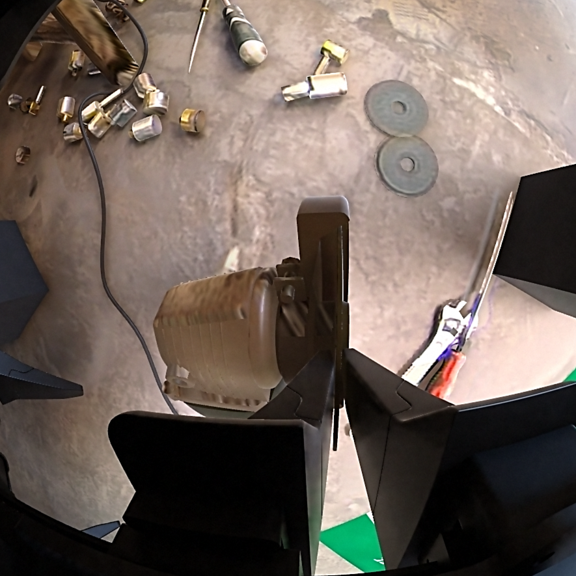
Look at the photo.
Q: How far do you reckon the red handled screwdriver at 435,384 is from the black power cord at 102,193?
A: 470 mm
Q: Is the short brass cylinder at 198,118 more than 500 mm from where the picture was taken? (Y/N)
A: N
Q: What's the extra depth of the red handled screwdriver at 435,384 beyond the spot at pixel 370,445?
A: 264 mm
Q: I want to know how far the spot at pixel 377,402 is from the camera.
A: 62 mm
Q: I'd like to know the distance between the short brass cylinder at 198,118 and the cutting disc at 427,174.
A: 270 mm
Q: Estimate how far from the lens the cutting disc at 427,174 is.
A: 314 mm
Q: Tell me the distance from the camera to the black power cord at 102,193.
A: 319 mm
